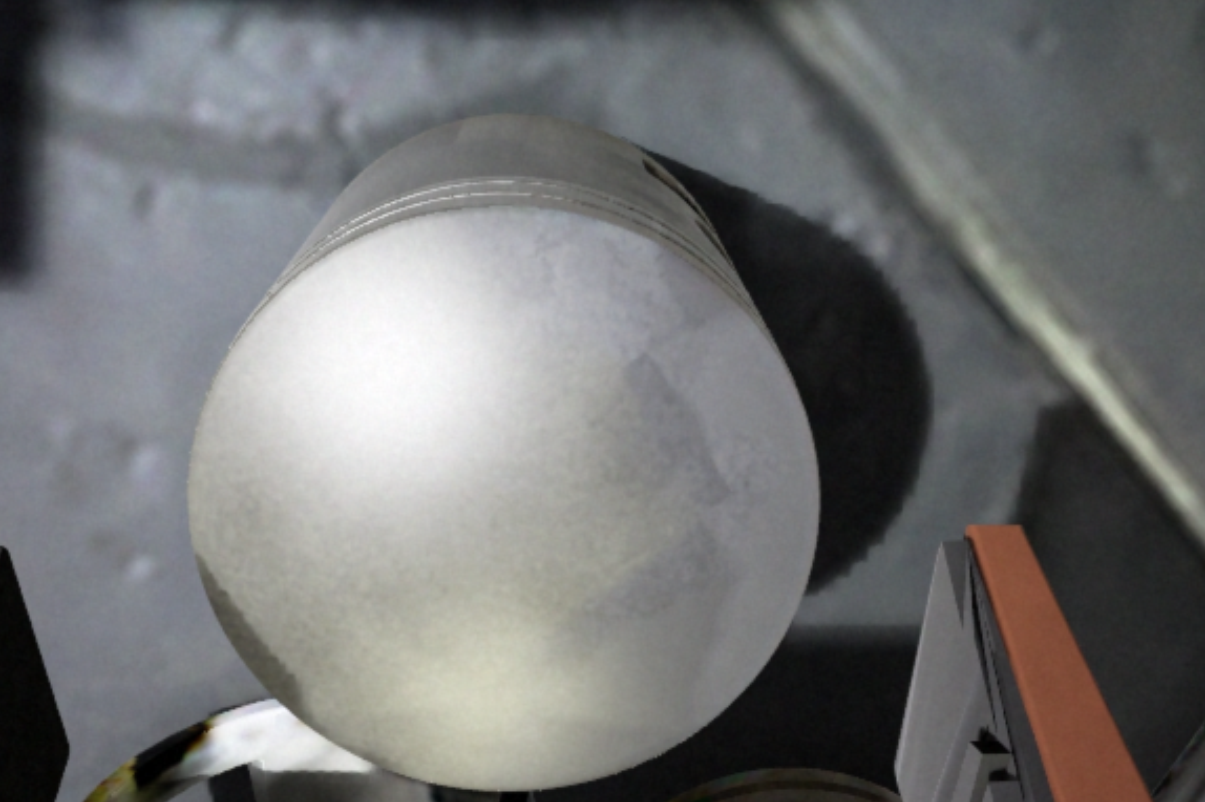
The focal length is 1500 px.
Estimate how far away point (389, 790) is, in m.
0.210
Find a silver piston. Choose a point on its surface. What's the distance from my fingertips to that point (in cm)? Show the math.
Where the fingertips would meet: pixel (473, 651), depth ≈ 12.5 cm
Silver piston: pixel (565, 580), depth ≈ 13.1 cm
Ahead = object depth − fingertip depth = 13.1 − 12.5 = 0.6 cm
Right of the fingertips ≈ 0.8 cm
Down from the fingertips ≈ -0.5 cm
Total distance = √(ahead² + right² + down²) = √(0.6² + 0.8² + (-0.5)²) = 1.1 cm
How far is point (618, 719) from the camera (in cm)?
13.9
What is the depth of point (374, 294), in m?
0.126
